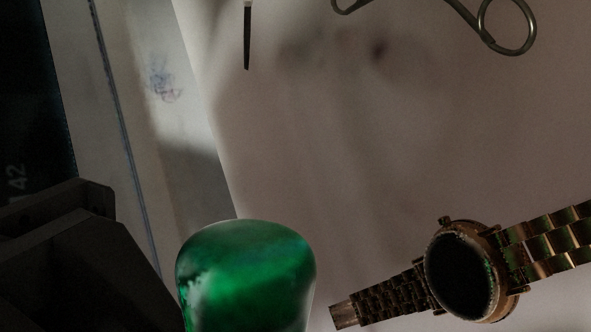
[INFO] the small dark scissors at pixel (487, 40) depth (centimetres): 18
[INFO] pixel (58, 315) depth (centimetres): 15
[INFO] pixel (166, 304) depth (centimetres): 14
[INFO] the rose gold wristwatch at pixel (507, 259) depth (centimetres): 18
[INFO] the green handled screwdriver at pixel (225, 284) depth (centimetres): 9
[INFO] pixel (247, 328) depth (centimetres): 9
